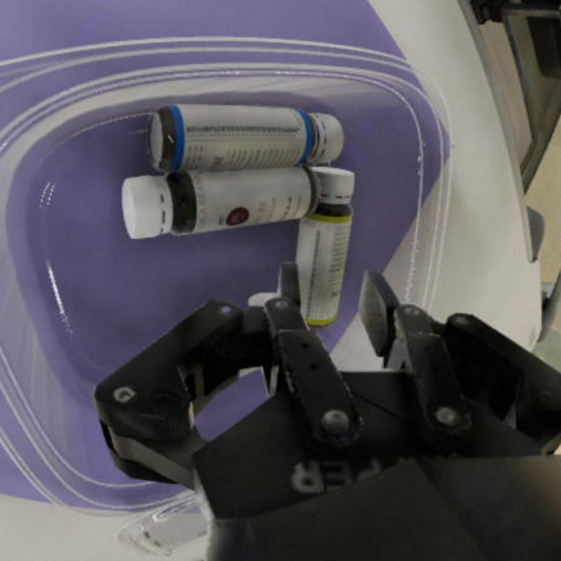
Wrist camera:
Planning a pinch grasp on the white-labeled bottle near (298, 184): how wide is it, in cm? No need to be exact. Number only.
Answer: 2
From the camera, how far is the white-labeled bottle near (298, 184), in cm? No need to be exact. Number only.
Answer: 15
